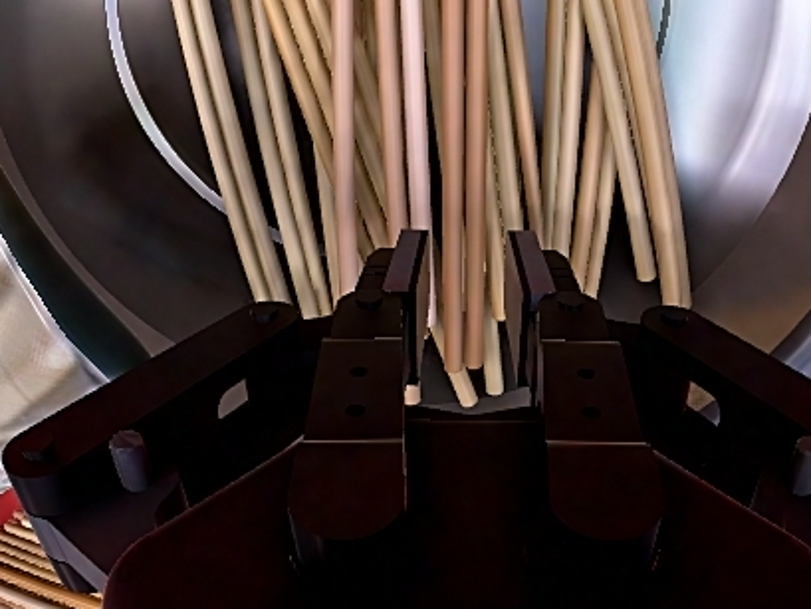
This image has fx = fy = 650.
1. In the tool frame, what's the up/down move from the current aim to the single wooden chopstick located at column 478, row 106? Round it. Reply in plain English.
In the wrist view, the vertical jog that puts the tool tip in line with the single wooden chopstick located at column 478, row 106 is 0.03 meters up.
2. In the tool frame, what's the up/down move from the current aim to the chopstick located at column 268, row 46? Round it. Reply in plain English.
In the wrist view, the vertical jog that puts the tool tip in line with the chopstick located at column 268, row 46 is 0.05 meters up.
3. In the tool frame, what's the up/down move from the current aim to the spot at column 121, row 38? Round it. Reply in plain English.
In the wrist view, the vertical jog that puts the tool tip in line with the spot at column 121, row 38 is 0.06 meters up.
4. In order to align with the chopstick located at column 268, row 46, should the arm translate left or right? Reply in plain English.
In this image, the chopstick located at column 268, row 46 sits on the gripper's left.
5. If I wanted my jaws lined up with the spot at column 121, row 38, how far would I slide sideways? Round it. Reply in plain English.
Relative to the jaws, the side-to-side position of the spot at column 121, row 38 is 0.12 meters to the left.
